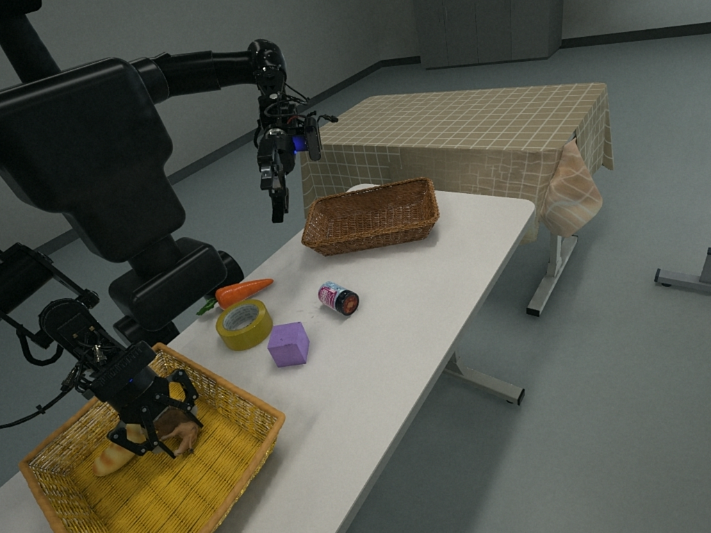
Behind the yellow croissant located at 113,452, at a greater camera distance, sits the yellow tape located at 248,334, by 15.9 centimeters.
From the camera's viewpoint, the farther of the purple block located at 292,347 and the spot at 609,258 is the spot at 609,258.
In the real scene, the yellow croissant located at 113,452 and the purple block located at 292,347 are separated by 33.5 centimeters, point to point.
A straight line from the stand located at 664,279 to the yellow tape located at 248,334 would be 166.3 centimeters long.
Ranking the spot at 555,526 and the orange carrot located at 226,292 by depth, the farther comes out as the spot at 555,526.
